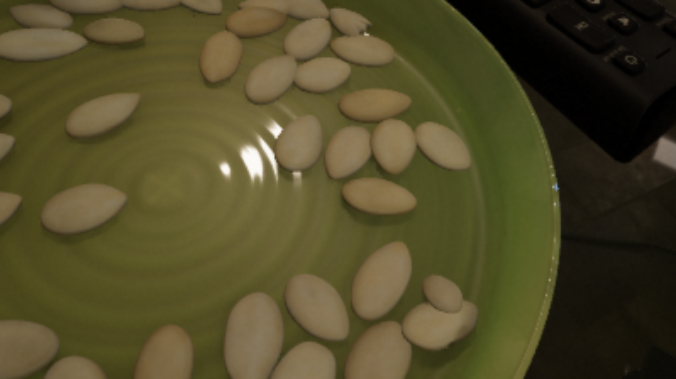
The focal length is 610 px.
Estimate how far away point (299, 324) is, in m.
0.131
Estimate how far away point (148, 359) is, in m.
0.121
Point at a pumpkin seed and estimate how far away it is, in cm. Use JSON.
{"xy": [202, 4], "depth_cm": 19.0}
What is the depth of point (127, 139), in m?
0.156
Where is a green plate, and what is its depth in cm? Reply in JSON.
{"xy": [209, 251], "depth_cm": 14.0}
